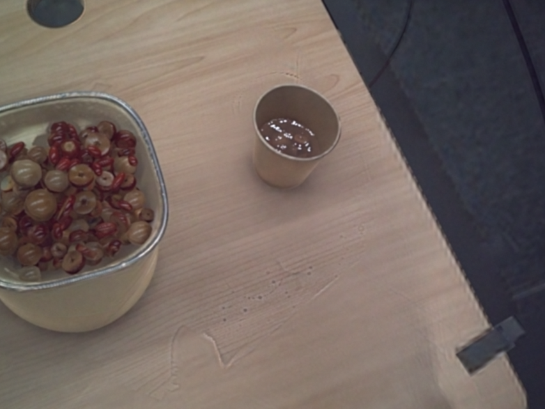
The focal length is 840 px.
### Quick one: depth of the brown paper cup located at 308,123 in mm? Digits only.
738

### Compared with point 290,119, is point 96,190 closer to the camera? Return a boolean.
True

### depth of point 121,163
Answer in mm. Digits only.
612

